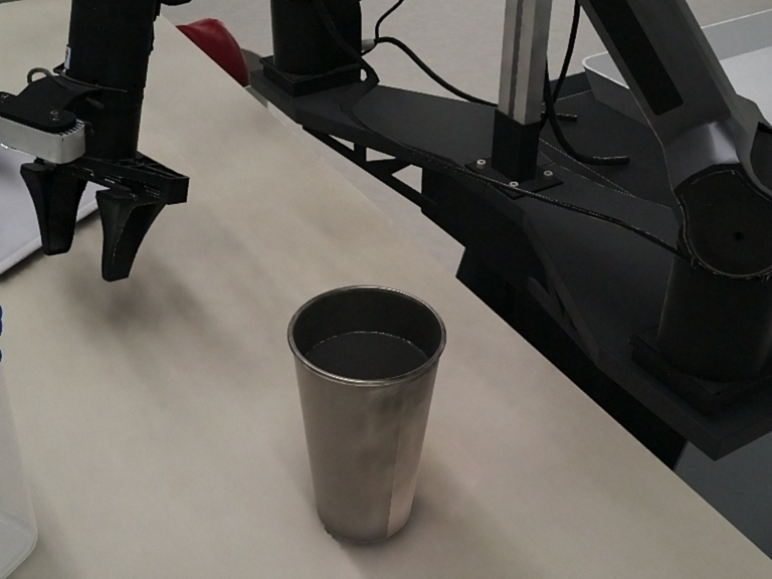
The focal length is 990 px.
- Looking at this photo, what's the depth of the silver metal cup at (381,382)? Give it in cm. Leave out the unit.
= 52.2
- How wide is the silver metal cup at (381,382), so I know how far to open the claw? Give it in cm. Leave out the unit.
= 7.6
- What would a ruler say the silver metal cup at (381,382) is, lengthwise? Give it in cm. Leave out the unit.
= 15.7
